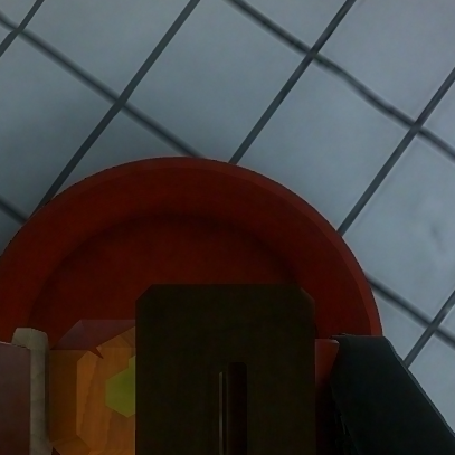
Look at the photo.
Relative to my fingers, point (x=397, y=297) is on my right.
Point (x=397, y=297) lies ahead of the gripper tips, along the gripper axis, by 16.7cm.
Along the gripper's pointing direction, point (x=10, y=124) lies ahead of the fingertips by 20.6cm.
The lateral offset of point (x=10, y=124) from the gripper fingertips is 3.7cm to the left.
